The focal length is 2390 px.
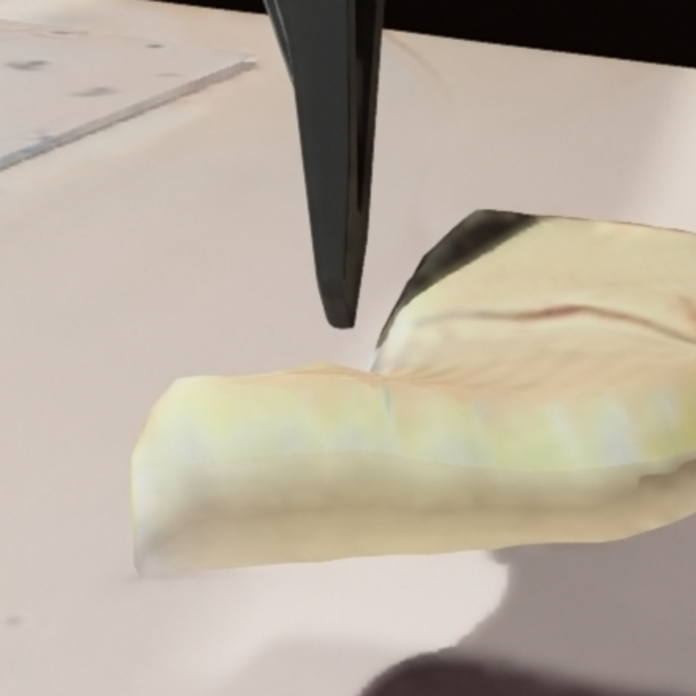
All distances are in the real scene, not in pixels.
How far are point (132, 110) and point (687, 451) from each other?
0.273 metres

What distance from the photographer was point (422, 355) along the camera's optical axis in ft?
0.971

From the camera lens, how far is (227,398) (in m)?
0.260

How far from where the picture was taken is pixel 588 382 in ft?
0.910

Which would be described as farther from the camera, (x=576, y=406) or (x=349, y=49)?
(x=349, y=49)

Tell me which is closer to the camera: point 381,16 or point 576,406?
point 576,406

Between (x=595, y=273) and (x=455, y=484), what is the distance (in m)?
0.062

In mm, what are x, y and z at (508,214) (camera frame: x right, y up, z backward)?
(23, 19, -340)

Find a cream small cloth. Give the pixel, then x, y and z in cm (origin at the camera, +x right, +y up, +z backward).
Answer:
(595, 397), at (2.8, -0.6, -27.3)

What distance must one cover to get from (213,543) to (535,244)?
86 millimetres

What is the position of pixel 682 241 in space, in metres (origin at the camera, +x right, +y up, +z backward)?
(0.046, 0.015, -0.328)

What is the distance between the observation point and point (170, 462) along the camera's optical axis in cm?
25.6

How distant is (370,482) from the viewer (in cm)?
26.3

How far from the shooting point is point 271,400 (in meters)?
0.260

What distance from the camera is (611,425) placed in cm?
27.1

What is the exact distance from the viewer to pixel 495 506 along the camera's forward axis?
267mm

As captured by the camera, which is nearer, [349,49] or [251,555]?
[251,555]

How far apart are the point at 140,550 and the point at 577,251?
92 millimetres
